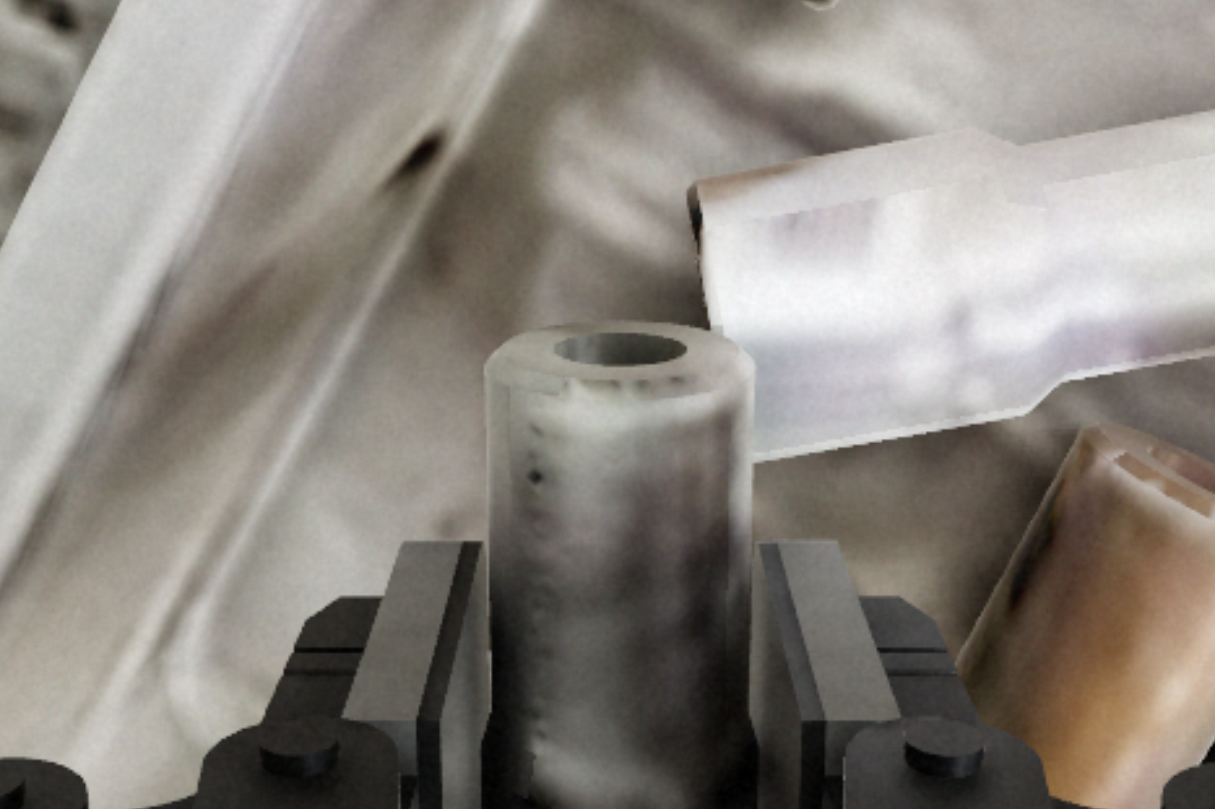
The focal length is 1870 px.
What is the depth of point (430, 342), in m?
0.19
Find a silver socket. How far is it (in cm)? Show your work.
Position in the image: (571, 727)
Edge pixels: (491, 702), (749, 702)
Apparent span = 749 − 491 = 258 px
Actual span ≈ 2.0 cm
Distance = focal length × actual span / apparent span = 1870 × 2.0 / 258 = 14.5 cm
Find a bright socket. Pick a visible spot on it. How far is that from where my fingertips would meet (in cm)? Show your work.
Where the fingertips would meet: pixel (620, 680), depth ≈ 15.4 cm
Bright socket: pixel (961, 326), depth ≈ 15.7 cm
Ahead = object depth − fingertip depth = 15.7 − 15.4 = 0.3 cm
Right of the fingertips ≈ 2.9 cm
Down from the fingertips ≈ -2.9 cm
Total distance = √(ahead² + right² + down²) = √(0.3² + 2.9² + (-2.9)²) = 4.1 cm
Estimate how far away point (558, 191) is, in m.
0.18
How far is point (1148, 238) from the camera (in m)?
0.16
